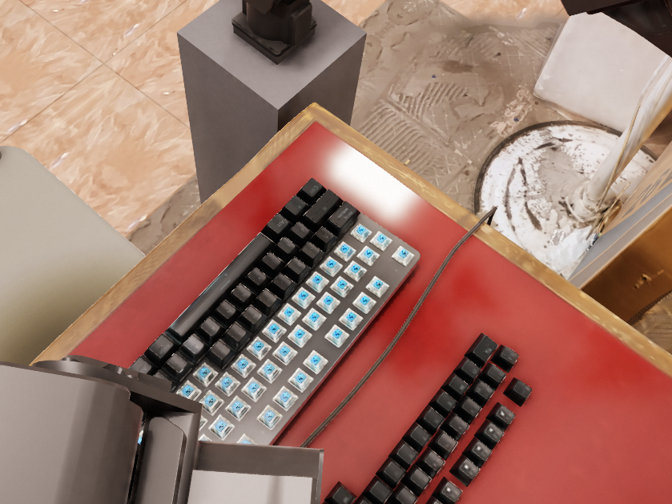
> How far into the scene is pixel <480, 395>, counting from the camera (m)?
The depth is 0.620 metres.
> Of the spacebar keycap located at <233, 272> and pixel <284, 33>, which is a longer way from the camera?
I think pixel <284, 33>.
> How distant is the spacebar keycap located at <233, 272> from pixel <480, 395> (m)?
Around 0.228 metres.
> What's the distance between pixel <106, 364> and pixel <476, 437> (m)?
They're about 0.385 metres apart.
> How far is pixel <220, 248> from me, looking through this camera (m)?
0.670 metres from the camera.
> In this picture, how far from the camera is pixel <476, 437> (m)?
Close to 0.616 metres.
> Tell me the distance from the viewpoint to pixel <656, 469>. Give it in m.
Depth: 0.617 metres.
> Please report the distance between the lens and pixel <365, 90>. Give it in m.
Depth: 1.785 metres.
